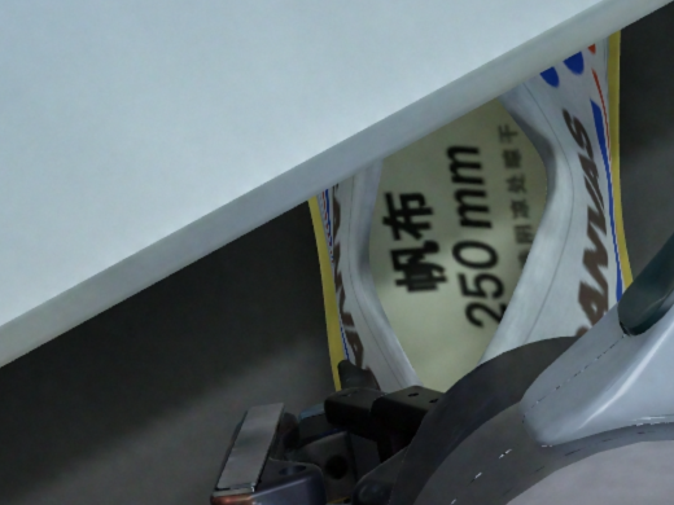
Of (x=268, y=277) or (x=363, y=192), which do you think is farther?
(x=268, y=277)

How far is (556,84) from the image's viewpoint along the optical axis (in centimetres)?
73.0

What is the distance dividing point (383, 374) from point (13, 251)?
0.170 metres

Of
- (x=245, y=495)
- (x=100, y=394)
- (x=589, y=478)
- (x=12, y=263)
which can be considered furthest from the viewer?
(x=100, y=394)

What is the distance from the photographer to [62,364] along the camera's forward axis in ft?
2.491

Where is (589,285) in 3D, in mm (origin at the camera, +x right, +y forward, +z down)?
(58, 716, 8)

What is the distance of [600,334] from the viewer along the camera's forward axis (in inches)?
21.18

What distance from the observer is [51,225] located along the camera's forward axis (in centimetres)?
55.3

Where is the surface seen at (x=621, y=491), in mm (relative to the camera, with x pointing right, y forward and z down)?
(45, 489, 38)

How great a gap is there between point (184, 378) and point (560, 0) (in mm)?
218

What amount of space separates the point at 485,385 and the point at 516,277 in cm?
16.4

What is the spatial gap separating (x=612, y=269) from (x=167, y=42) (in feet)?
0.618

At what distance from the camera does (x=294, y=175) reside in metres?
0.559

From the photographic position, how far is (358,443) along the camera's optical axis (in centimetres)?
67.3

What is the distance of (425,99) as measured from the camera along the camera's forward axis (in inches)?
22.20

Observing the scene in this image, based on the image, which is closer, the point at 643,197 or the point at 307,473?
the point at 307,473

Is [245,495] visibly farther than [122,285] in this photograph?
Yes

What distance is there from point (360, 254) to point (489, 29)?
14.3 centimetres

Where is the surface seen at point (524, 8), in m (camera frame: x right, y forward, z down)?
(0.035, 0.572, -0.045)

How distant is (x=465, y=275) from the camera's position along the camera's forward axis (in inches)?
29.57

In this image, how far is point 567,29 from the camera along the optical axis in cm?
57.3

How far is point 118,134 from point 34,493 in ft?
0.671

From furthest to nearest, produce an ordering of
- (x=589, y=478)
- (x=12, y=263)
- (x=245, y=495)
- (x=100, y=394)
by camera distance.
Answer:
(x=100, y=394), (x=245, y=495), (x=12, y=263), (x=589, y=478)
